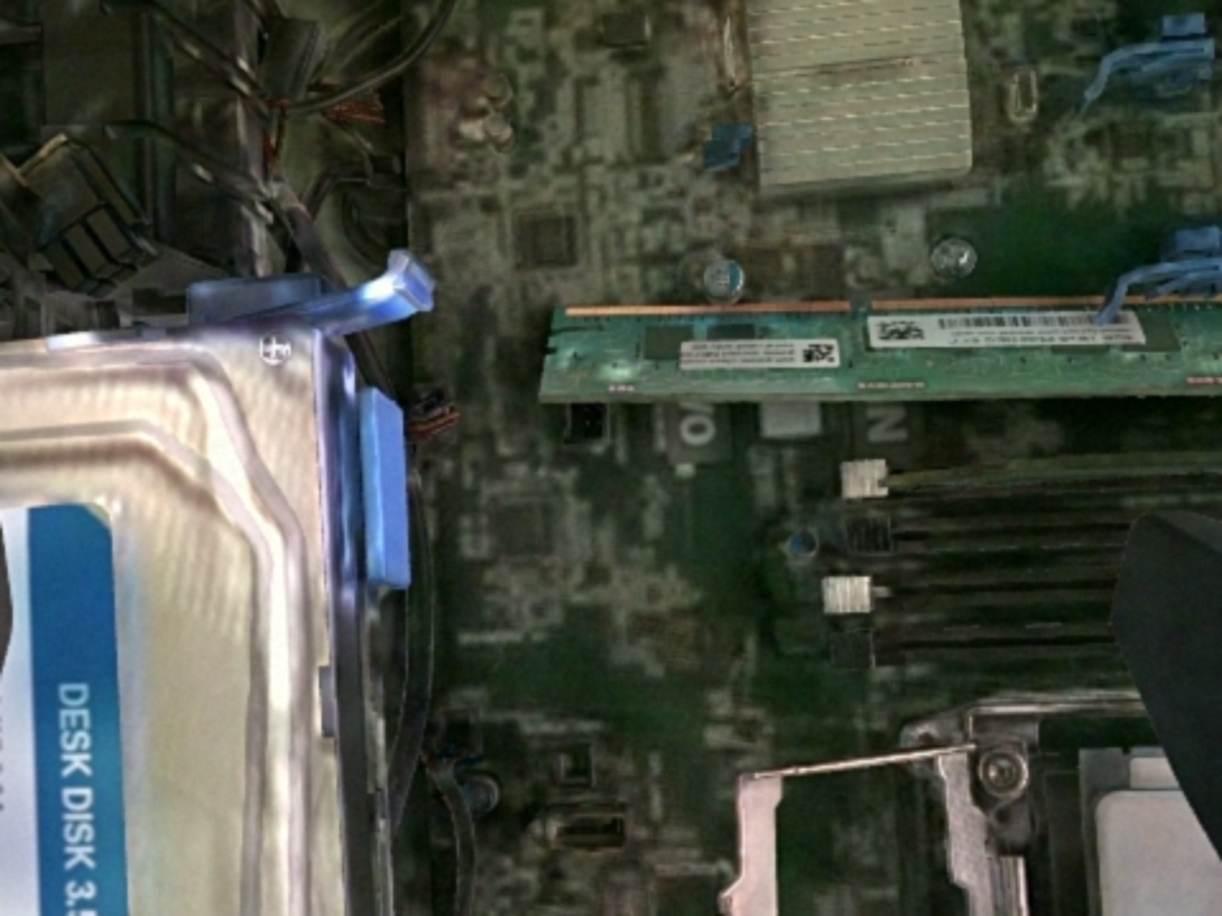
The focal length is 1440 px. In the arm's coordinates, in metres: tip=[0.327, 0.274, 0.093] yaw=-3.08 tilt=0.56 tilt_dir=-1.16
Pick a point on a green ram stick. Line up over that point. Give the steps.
Green ram stick: at (746, 350)
Where the gripper would land: (666, 590)
Offset right in the image ≈ 0.016 m
Offset up in the image ≈ 0.045 m
Image right, in the arm's axes = (cos(yaw), sin(yaw)) = (cos(-3.08), sin(-3.08)) = (-0.998, -0.062)
Image up, in the arm's axes = (-sin(yaw), cos(yaw)) = (0.062, -0.998)
Move = offset right × image right + offset up × image up = 0.016 × (-0.998, -0.062) + 0.045 × (0.062, -0.998) = (-0.013, -0.046) m
Target = tip + move = (0.327, 0.274) + (-0.013, -0.046) = (0.314, 0.228) m
Distance to move = √((-0.013)² + (-0.046)²) = 0.048 m
Already lined up (within 0.02 m)? 0.048 ≥ 0.02, so no
